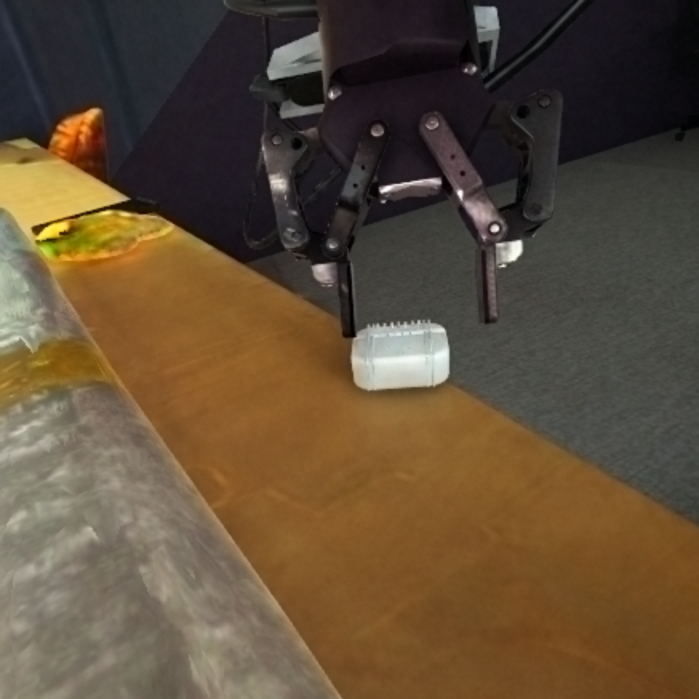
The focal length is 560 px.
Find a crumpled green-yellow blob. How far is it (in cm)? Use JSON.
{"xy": [112, 240], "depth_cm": 55.5}
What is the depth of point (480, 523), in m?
0.202
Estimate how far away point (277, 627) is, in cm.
9.7
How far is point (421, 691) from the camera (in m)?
0.154
